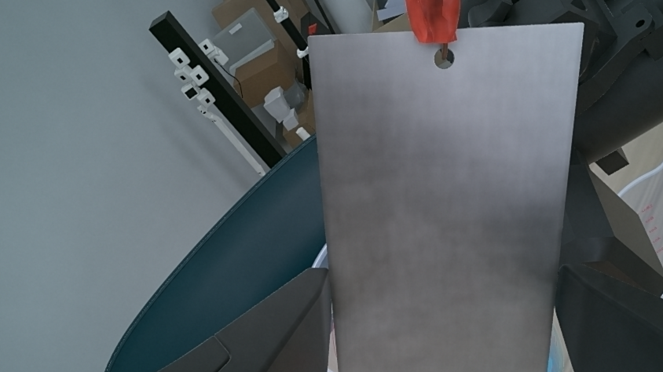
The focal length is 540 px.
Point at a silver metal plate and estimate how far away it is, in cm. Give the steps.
Pixel: (462, 220)
Edges: (325, 230), (562, 230)
Span in the image = 562 - 325 = 237 px
Real span ~ 4.4 cm
Distance from the camera = focal length * real span / span in the image = 540 * 4.4 / 237 = 10.0 cm
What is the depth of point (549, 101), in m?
0.090
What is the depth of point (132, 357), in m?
0.506
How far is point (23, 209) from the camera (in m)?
1.043
